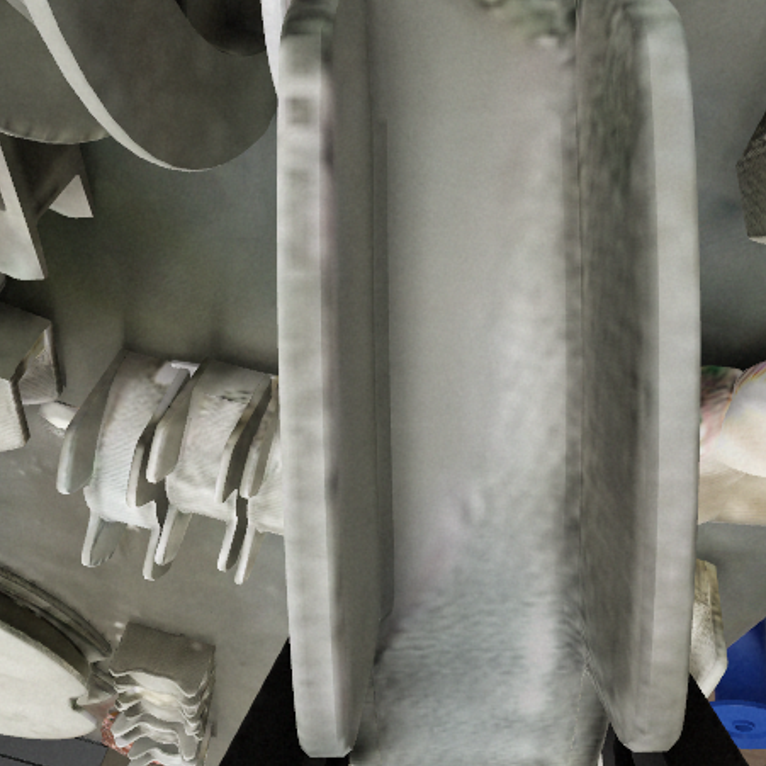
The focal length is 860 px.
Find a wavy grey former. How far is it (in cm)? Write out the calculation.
Location: (179, 736)
Endpoints: (114, 723), (200, 751)
Apparent span = sqrt((200 - 114)^2 + (751 - 723)^2) = 90 px
Physical span ≈ 6.2 cm
Depth = focal length * physical span / apparent span = 860 * 6.2 / 90 = 59.2 cm
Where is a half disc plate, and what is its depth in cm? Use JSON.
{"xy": [11, 670], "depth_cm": 55.0}
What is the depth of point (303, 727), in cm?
6.6
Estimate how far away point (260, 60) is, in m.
0.221
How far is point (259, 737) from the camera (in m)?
0.078
